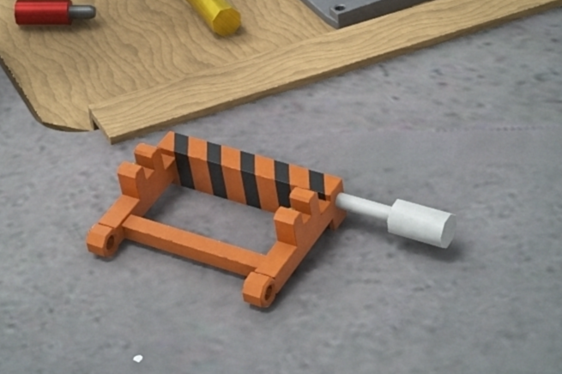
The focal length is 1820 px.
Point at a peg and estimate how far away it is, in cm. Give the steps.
Location: (47, 7)
Opposite edges: (14, 12), (96, 12)
Apparent span = 96 - 14 = 82 px
Physical span: about 4.5 cm
Distance = focal length * physical span / apparent span = 1820 * 4.5 / 82 = 99.9 cm
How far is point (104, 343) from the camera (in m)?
0.77
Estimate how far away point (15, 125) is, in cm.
91.1
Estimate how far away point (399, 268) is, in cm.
79.1
